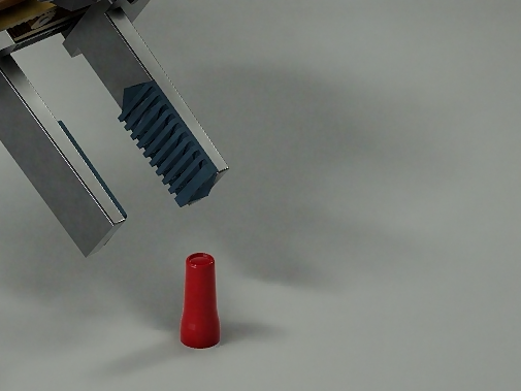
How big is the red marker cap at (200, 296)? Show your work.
Actual size ≈ 3.4 cm
Opposite edges: (200, 253), (200, 348)
Size in pixels = 348 − 253 = 95 px
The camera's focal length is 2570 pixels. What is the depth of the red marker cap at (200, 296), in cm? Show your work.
Distance from the camera = focal length × actual size / size in pixels = 2570 × 3.4 / 95 = 92.0 cm
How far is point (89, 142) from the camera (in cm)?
103.5
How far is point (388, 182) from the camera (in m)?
1.003
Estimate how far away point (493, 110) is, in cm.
105.5
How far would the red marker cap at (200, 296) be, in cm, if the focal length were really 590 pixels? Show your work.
Distance from the camera = focal length × actual size / size in pixels = 590 × 3.4 / 95 = 21.1 cm
